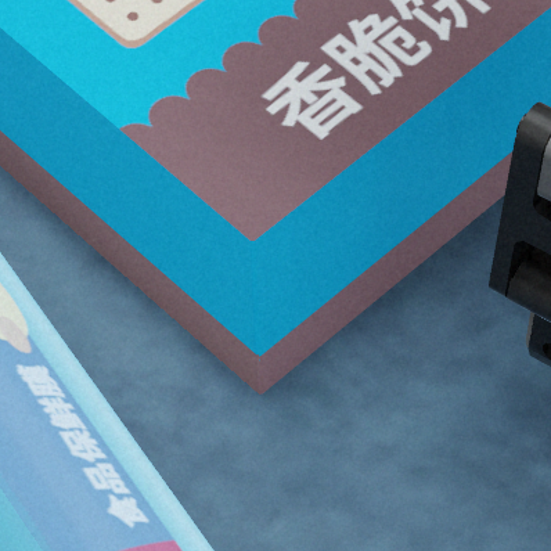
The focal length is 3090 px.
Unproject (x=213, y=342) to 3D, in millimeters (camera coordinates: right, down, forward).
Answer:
(-16, 17, 793)

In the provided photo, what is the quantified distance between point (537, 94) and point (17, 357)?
0.568ft

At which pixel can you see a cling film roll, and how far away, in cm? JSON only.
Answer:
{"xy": [112, 550], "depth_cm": 70.3}

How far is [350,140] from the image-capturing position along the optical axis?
2.554 ft

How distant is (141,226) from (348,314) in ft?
0.19

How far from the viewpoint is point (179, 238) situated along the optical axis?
781mm

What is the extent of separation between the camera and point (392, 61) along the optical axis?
79.7 centimetres

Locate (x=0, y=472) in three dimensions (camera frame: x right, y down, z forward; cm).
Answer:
(-6.4, 4.6, 72.2)

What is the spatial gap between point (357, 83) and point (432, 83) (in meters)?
0.02

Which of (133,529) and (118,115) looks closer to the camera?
(133,529)

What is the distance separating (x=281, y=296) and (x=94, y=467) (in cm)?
8.3

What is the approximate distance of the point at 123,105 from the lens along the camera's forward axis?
2.566 feet

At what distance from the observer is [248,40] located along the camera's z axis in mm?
799

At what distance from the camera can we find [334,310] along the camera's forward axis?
2.616 feet

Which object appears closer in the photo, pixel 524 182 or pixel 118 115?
pixel 524 182

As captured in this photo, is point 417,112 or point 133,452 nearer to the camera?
point 133,452

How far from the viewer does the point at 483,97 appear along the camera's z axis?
80.7 centimetres

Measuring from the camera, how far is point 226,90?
0.79 meters
